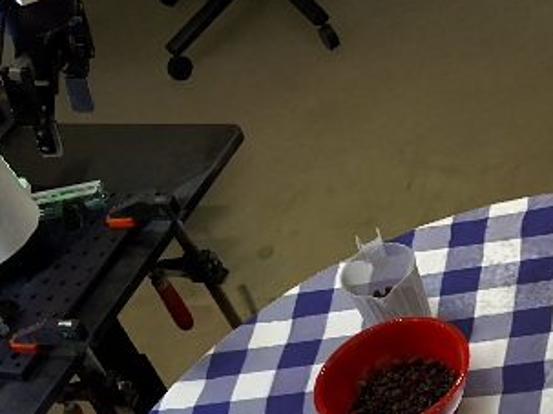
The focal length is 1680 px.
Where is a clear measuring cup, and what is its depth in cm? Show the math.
Location: (391, 267)
Endpoints: (343, 290), (417, 268)
Apparent size = sqrt((417 - 343)**2 + (290 - 268)**2) = 77 px
Real size ~ 8.1 cm
Distance from the camera = focal length * real size / apparent size = 1680 * 8.1 / 77 = 176.7 cm
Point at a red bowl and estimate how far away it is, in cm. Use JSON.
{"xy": [444, 347], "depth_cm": 170.7}
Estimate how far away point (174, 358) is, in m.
3.126
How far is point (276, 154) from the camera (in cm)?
350.7
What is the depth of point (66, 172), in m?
2.103
